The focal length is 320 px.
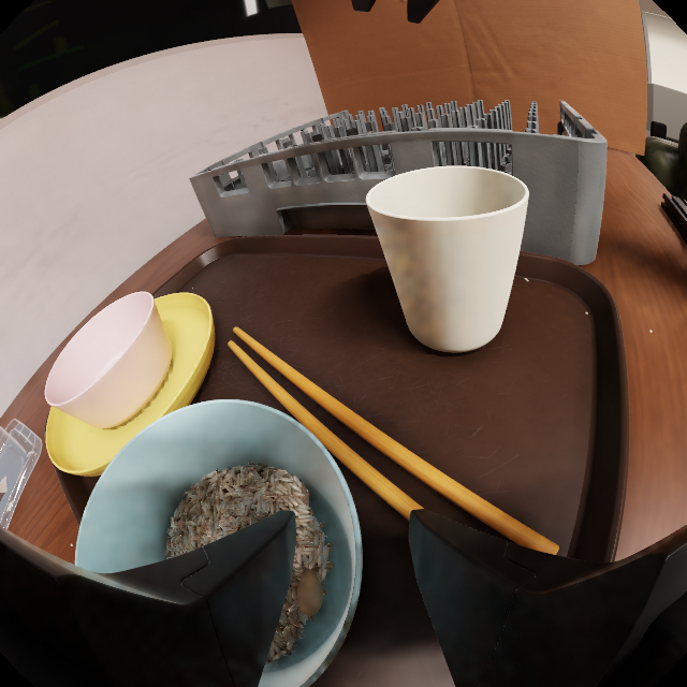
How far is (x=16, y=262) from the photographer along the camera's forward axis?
0.904 ft

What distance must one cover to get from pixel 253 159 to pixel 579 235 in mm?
317

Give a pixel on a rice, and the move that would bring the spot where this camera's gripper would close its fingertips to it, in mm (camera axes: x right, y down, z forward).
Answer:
(181, 523), offset (-79, 33, 42)

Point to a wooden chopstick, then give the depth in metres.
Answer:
[349,459], 0.133 metres

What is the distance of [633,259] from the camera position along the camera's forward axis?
187mm

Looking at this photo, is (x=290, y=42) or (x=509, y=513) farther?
(x=290, y=42)

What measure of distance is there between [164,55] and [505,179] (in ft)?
2.097

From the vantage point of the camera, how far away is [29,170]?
9.77 inches

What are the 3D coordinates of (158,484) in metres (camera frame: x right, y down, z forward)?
(-0.088, 0.067, 0.124)

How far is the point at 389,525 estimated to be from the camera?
0.375ft

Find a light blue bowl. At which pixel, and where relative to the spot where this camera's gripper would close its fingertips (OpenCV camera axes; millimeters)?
(178, 451), offset (-79, -2, 49)

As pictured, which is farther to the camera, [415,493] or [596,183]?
[596,183]

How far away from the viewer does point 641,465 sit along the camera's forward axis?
0.095 m

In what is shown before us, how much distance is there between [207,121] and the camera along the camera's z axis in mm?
478

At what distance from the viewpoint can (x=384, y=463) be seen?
13.5 centimetres

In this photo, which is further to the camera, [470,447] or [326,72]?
[326,72]

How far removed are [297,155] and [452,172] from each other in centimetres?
17.8

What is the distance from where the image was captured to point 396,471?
13.1cm

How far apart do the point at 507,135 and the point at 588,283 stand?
114mm

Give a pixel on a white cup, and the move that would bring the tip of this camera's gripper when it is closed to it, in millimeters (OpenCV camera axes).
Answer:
[442, 229], offset (33, -94, 28)

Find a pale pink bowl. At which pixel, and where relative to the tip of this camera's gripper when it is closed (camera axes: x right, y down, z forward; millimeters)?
[131, 369], offset (-138, -35, 93)

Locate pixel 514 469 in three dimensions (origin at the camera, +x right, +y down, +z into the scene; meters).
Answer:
(0.073, 0.054, 0.115)
